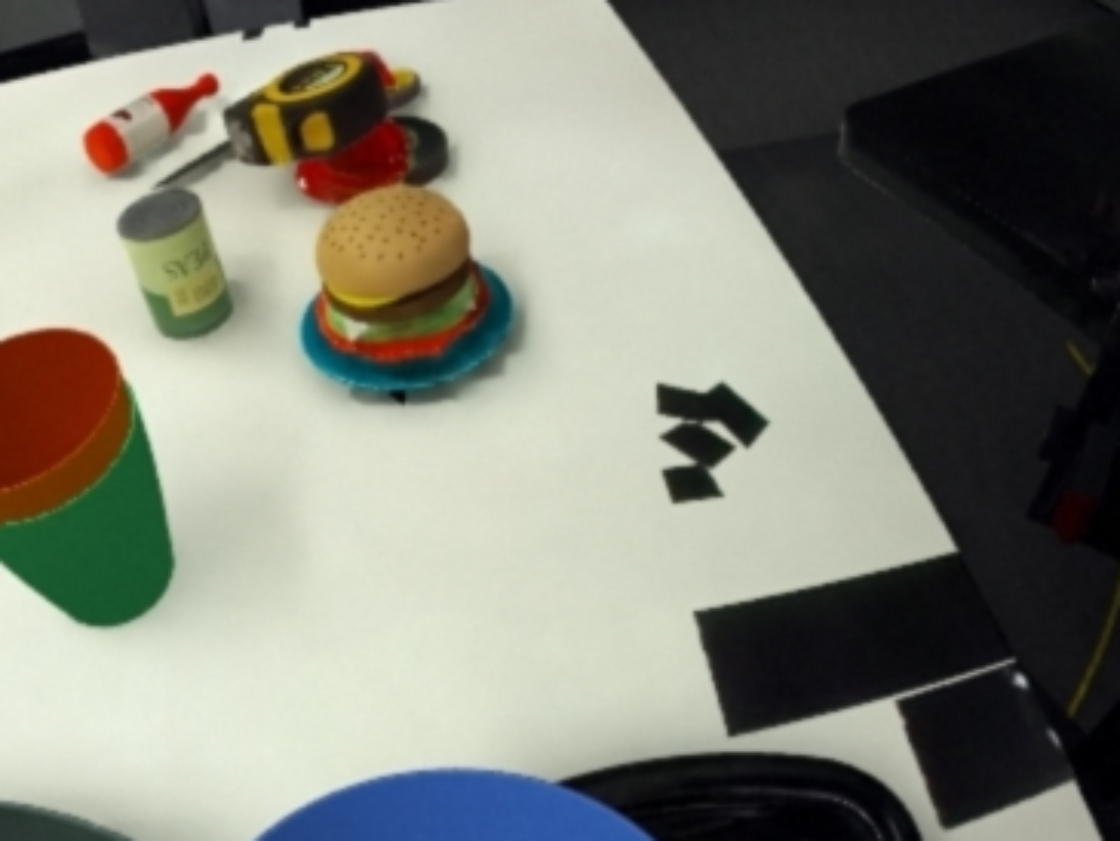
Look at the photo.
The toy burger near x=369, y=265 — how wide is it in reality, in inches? 2.6
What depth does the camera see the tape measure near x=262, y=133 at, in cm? 50.9
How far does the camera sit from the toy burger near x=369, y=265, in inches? 15.0
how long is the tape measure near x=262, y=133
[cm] 9.4
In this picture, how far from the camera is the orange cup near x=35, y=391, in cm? 32.1
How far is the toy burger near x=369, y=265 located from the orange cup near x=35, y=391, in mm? 143
